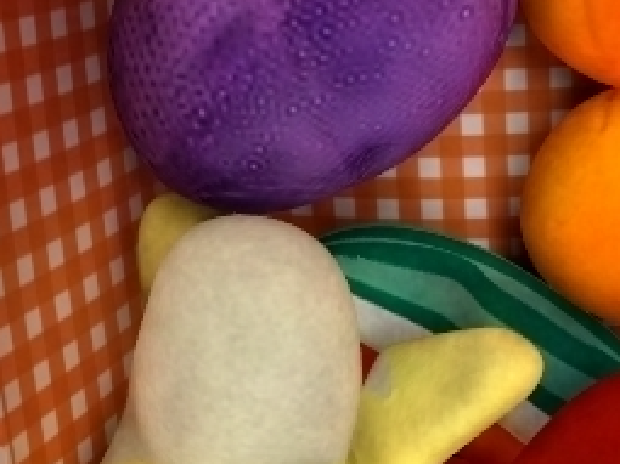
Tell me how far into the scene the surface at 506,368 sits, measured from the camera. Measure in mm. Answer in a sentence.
From the lens, the surface at 506,368 is about 238 millimeters away.

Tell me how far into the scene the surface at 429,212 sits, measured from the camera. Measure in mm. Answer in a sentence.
From the lens, the surface at 429,212 is about 307 millimeters away.

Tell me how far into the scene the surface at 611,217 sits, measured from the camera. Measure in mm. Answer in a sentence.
From the lens, the surface at 611,217 is about 259 millimeters away.

